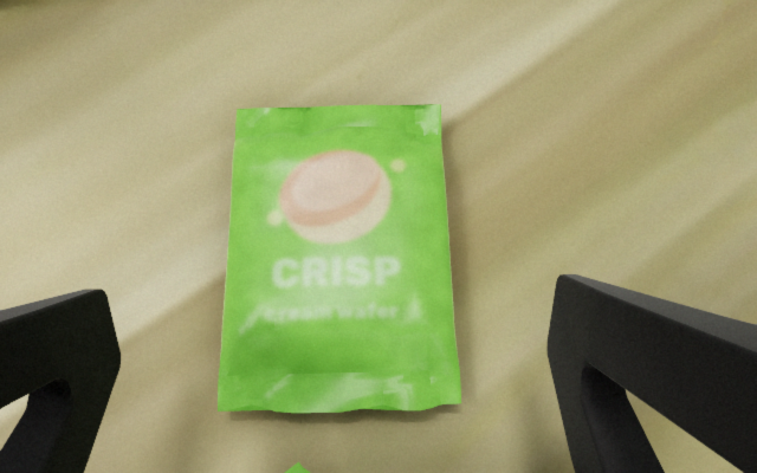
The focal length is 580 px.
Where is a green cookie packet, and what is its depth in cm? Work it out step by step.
Position in the image: (349, 238)
Endpoints: (335, 105), (339, 412)
Apparent span = √((339 − 335)² + (412 − 105)²) = 307 px
True span ≈ 7.1 cm
Distance = focal length × true span ÷ apparent span = 580 × 7.1 ÷ 307 = 13.4 cm
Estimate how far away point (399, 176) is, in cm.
13.0
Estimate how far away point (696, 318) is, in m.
0.055
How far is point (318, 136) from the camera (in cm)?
13.5
